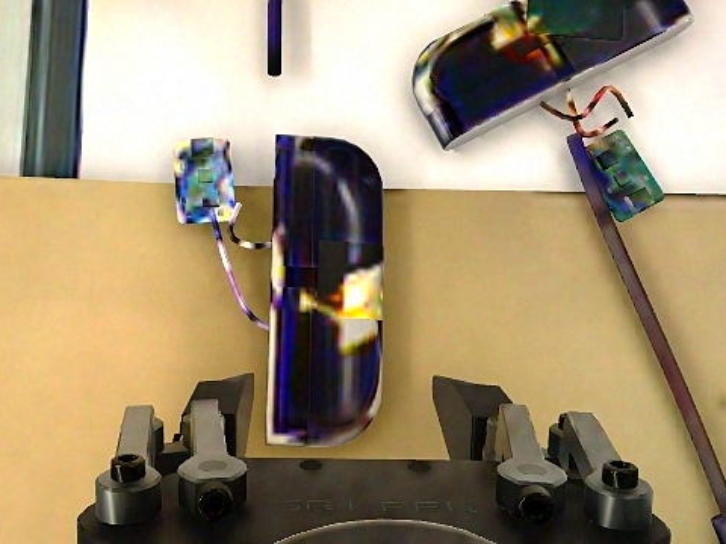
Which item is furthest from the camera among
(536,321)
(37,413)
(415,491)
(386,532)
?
(536,321)

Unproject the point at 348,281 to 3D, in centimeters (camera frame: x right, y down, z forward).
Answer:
(-0.5, 0.3, 24.9)

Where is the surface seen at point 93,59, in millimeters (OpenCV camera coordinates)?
(-100, -79, 274)

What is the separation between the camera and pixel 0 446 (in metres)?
0.239

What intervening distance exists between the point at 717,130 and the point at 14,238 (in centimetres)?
25.4

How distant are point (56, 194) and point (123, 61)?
57 millimetres

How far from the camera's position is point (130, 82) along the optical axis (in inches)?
10.76

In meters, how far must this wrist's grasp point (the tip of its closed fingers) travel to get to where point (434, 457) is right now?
0.046

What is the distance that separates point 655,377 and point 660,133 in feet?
0.293

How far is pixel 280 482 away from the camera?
0.131 metres

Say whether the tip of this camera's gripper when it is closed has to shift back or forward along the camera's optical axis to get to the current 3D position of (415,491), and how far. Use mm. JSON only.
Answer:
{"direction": "back", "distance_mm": 106}

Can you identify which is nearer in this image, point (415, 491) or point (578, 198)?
point (415, 491)

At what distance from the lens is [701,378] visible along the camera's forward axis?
26.6 cm

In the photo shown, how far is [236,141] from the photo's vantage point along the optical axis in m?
0.272

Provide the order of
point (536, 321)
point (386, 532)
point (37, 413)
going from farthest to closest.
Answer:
point (536, 321)
point (37, 413)
point (386, 532)

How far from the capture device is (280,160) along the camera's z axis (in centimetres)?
25.1

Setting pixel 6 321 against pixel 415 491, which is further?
pixel 6 321

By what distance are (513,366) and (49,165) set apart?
0.589 feet

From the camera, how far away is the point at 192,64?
0.905 feet

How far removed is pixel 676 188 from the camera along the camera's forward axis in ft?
0.920

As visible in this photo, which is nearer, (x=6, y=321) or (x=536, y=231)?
(x=6, y=321)

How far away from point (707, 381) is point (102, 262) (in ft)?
0.694

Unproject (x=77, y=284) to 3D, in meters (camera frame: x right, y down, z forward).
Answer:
(-0.097, 0.004, 0.251)

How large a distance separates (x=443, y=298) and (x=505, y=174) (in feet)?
0.171

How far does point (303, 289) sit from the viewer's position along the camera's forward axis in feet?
0.805

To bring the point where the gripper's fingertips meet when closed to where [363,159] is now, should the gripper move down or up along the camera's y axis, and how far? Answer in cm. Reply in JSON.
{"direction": "up", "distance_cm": 7.3}

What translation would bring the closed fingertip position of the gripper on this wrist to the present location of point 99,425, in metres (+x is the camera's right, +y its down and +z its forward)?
(-0.081, 0.016, 0.010)
